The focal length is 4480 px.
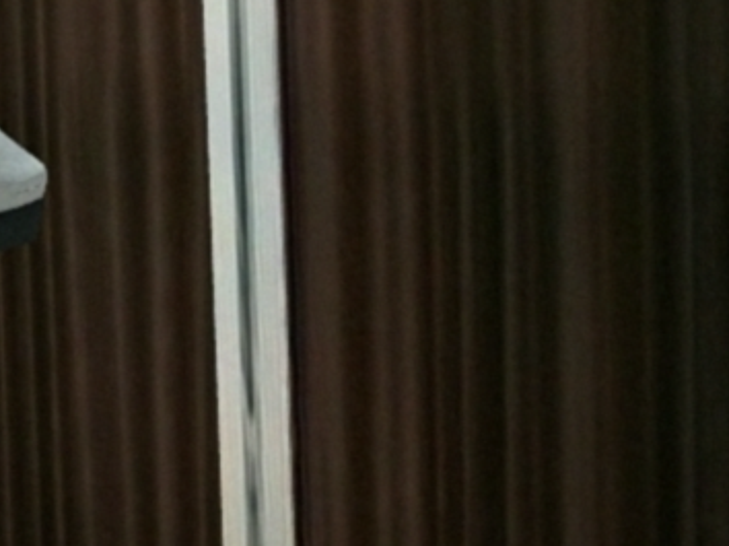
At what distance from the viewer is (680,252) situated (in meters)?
3.053

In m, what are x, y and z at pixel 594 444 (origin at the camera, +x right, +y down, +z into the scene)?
(0.159, 0.118, 3.096)

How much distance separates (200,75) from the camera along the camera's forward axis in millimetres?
3155

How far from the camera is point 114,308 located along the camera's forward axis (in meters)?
3.240

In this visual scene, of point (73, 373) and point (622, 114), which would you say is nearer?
point (622, 114)

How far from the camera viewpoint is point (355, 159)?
3116 millimetres

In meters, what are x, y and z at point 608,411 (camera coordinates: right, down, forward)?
(0.168, 0.095, 3.088)

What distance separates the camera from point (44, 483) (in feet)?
10.845

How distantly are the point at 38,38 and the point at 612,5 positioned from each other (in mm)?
454

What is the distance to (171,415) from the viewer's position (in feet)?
10.569

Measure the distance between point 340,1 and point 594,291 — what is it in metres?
0.266

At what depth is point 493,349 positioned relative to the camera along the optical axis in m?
3.107

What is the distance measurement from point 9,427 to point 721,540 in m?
0.568

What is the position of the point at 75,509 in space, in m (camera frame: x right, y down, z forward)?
(-0.213, 0.174, 3.292)

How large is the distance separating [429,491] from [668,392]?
0.191m

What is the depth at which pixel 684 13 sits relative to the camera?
3.025 meters

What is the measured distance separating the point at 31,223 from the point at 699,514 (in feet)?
2.493

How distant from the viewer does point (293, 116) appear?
3.124 meters

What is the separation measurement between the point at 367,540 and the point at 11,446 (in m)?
0.315
